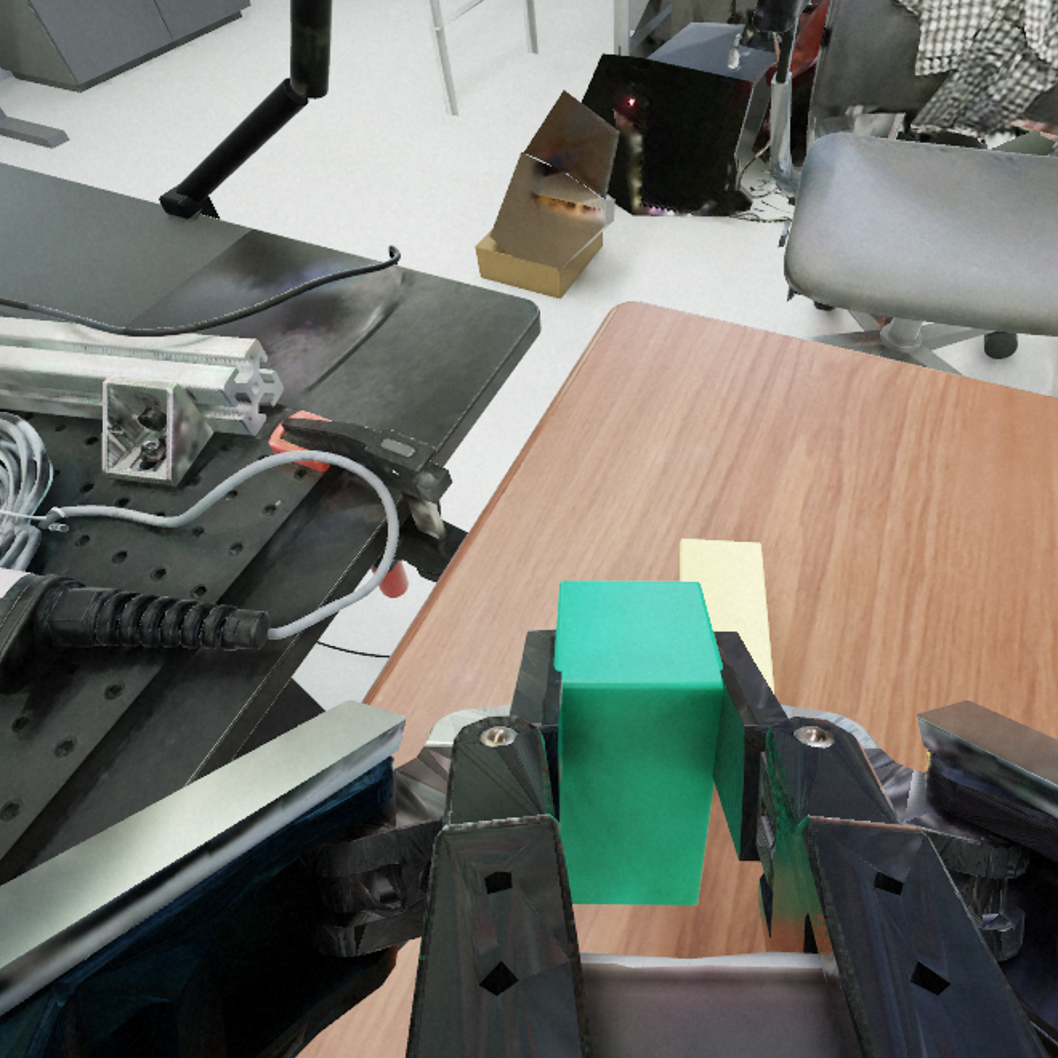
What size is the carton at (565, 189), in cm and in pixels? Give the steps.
True size ≈ 42.0 cm
Edge pixels: (517, 288), (601, 118)
Apparent size = √((601 - 517)² + (288 - 118)²) = 190 px
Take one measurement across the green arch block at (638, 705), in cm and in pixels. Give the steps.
True size ≈ 6.5 cm
Edge pixels: (638, 580), (638, 905)
Apparent size = 905 - 580 = 325 px
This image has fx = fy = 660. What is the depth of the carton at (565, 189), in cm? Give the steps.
Distance from the camera = focal length · true size / apparent size = 660 · 42.0 / 190 = 145.9 cm
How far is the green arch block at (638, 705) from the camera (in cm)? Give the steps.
Distance from the camera = focal length · true size / apparent size = 660 · 6.5 / 325 = 13.2 cm
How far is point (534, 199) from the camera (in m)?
1.420
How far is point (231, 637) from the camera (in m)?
0.280
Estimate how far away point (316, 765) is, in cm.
7.2
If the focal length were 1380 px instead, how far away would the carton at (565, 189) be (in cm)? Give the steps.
Distance from the camera = focal length · true size / apparent size = 1380 · 42.0 / 190 = 305.1 cm
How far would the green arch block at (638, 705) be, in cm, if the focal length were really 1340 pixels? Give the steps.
Distance from the camera = focal length · true size / apparent size = 1340 · 6.5 / 325 = 26.8 cm
